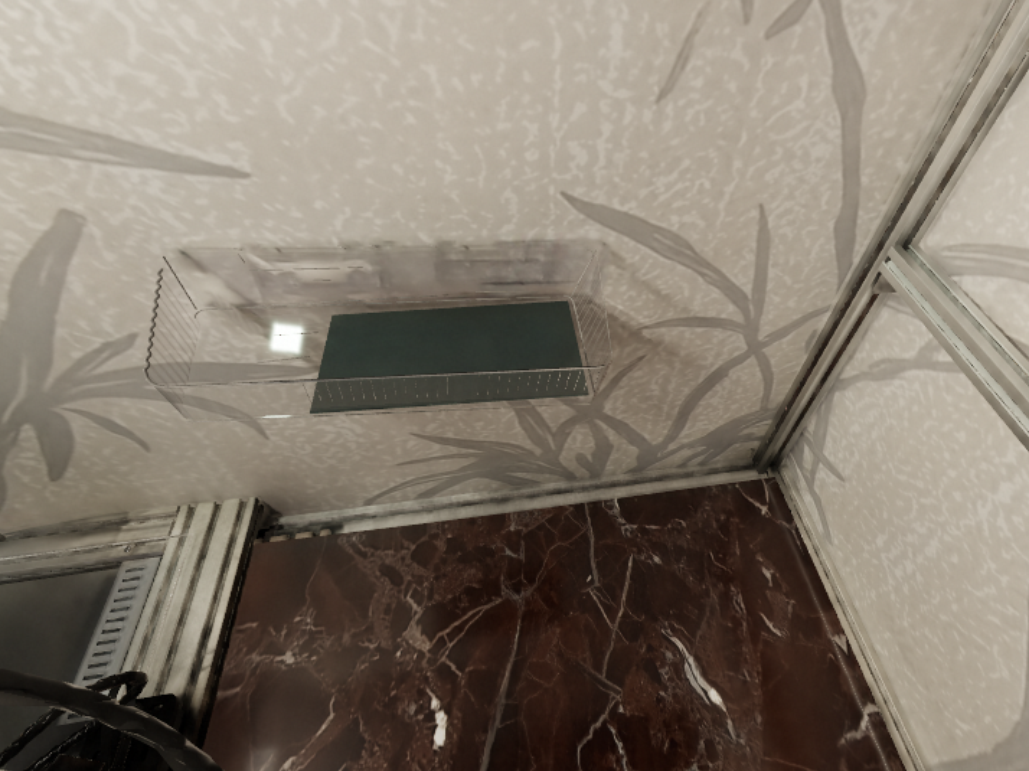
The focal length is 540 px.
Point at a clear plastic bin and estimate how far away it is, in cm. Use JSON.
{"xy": [241, 326], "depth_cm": 47.8}
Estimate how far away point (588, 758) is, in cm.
54.9
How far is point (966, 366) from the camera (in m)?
0.45
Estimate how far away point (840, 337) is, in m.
0.62
